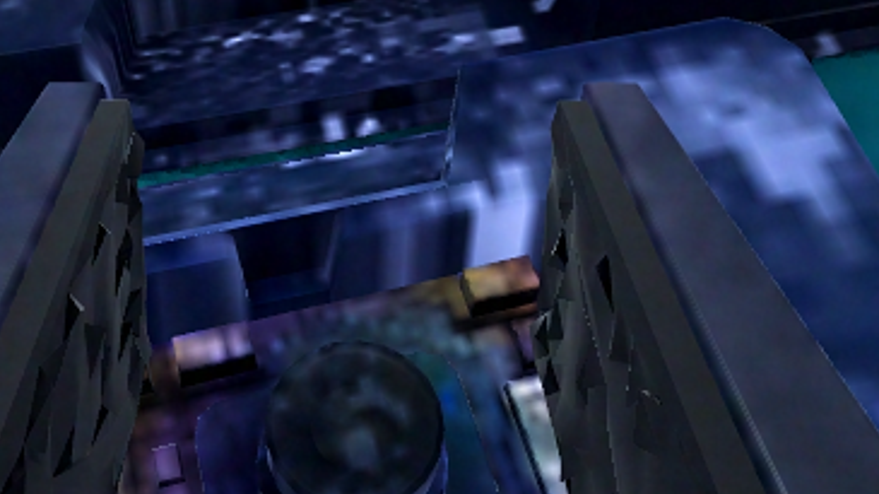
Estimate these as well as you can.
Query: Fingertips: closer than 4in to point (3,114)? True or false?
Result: true
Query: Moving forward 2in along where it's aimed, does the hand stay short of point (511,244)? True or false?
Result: false
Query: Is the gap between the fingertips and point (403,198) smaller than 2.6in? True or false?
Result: true
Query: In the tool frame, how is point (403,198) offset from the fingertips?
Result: 0.2in right / 0.5in down / 1.1in forward
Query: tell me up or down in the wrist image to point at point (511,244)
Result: down
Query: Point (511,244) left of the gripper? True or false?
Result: false
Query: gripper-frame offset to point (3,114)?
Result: 1.5in left / 0.5in down / 1.9in forward
